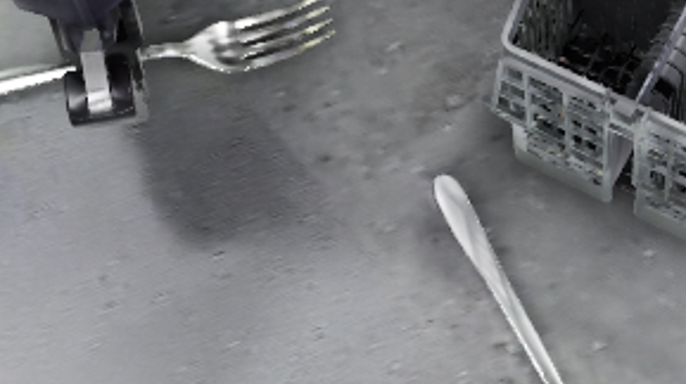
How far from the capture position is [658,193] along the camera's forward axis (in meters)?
1.088

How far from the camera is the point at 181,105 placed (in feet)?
3.828

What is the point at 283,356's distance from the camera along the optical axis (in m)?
1.122

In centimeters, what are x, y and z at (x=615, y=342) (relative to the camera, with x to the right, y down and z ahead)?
(11.6, 6.4, 111.6)

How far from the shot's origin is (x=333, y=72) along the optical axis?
1.168 meters

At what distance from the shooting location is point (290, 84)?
1.167m

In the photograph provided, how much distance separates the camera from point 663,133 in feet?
3.362

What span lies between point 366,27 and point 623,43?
11.4 centimetres

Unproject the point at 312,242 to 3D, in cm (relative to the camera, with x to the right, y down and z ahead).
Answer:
(-1.3, 2.2, 114.0)

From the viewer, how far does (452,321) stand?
1.124 meters

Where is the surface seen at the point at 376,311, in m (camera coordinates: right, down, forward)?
(0.014, 0.052, 1.127)

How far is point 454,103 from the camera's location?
116.0 centimetres

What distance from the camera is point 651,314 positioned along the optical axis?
1.120 m
